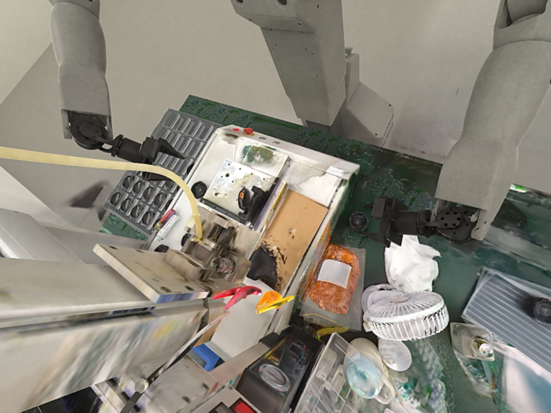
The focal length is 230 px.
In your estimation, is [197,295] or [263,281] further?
[263,281]

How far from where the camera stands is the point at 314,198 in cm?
58.0

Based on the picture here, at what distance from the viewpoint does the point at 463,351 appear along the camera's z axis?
1.467 feet

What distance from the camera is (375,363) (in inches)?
17.68

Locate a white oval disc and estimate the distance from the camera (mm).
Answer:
(396, 351), 472 mm

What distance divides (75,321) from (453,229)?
54.2 cm

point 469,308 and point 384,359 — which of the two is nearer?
point 384,359

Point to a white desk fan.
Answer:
(399, 304)

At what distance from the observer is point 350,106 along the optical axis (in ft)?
3.640

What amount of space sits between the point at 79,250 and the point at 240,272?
0.464 metres

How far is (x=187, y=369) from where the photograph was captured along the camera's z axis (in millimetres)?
273

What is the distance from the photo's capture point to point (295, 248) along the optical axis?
552 millimetres

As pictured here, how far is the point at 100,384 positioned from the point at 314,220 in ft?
1.437

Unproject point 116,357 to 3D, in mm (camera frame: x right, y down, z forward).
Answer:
(-140, 135, 219)

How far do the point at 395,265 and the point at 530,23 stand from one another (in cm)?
52.0

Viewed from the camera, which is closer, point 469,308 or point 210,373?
point 210,373

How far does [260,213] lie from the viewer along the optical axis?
0.559m

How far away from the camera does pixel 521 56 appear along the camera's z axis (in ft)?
1.120

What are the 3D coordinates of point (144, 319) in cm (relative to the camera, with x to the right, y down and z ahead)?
(-12.2, 10.7, 23.0)
